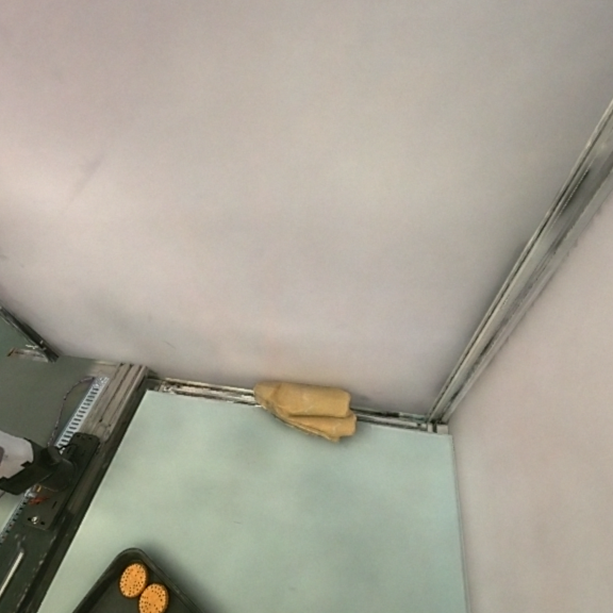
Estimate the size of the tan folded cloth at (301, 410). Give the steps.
Physical span ~ 21.2 cm
Edge pixels: (259, 405), (356, 417)
Span in the image = sqrt((356 - 259)**2 + (417 - 405)**2) = 98 px
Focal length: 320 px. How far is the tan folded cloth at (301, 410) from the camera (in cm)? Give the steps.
Distance = focal length * physical span / span in the image = 320 * 21.2 / 98 = 69.2 cm
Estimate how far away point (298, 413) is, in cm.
68.2
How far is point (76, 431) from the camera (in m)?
0.79
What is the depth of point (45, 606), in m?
0.58
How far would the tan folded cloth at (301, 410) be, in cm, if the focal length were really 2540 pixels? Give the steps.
Distance = focal length * physical span / span in the image = 2540 * 21.2 / 98 = 549.5 cm
